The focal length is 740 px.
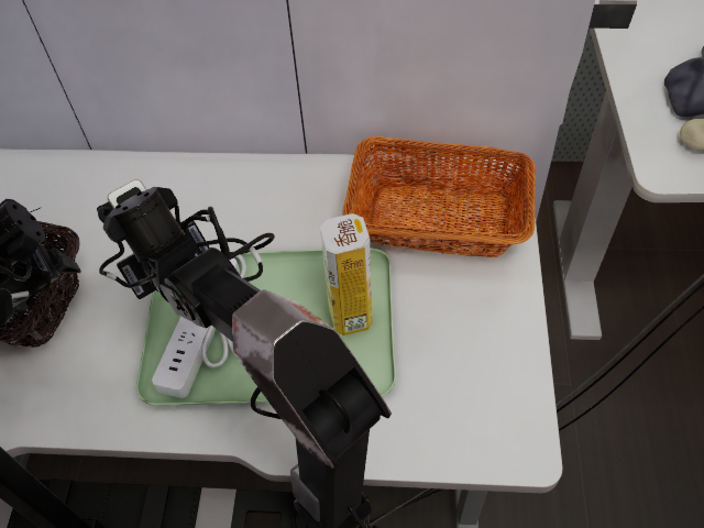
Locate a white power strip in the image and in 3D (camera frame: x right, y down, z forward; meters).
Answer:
(179, 375), at (-0.246, 0.160, 1.062)

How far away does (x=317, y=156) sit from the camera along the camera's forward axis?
135.0 centimetres

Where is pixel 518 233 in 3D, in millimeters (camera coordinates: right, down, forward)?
(251, -46, 1119)

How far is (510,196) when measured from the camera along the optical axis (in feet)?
4.065

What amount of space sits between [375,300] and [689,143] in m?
0.633

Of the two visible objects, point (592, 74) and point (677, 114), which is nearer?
point (677, 114)

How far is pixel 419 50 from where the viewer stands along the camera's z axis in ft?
3.781

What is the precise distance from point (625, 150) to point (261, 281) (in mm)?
697

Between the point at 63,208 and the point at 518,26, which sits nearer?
the point at 518,26

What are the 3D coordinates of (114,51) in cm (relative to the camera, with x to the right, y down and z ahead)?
(-37.8, -34.0, 118.5)

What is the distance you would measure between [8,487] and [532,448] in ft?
2.143

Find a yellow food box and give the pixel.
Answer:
(348,300)

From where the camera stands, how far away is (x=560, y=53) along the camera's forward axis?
3.796ft

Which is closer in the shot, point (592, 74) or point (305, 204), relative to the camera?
point (305, 204)

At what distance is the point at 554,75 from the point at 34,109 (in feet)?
2.919

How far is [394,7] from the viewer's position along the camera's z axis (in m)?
1.092

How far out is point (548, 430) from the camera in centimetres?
103.0

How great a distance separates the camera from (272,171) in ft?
4.374

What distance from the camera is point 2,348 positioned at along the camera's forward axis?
1140mm
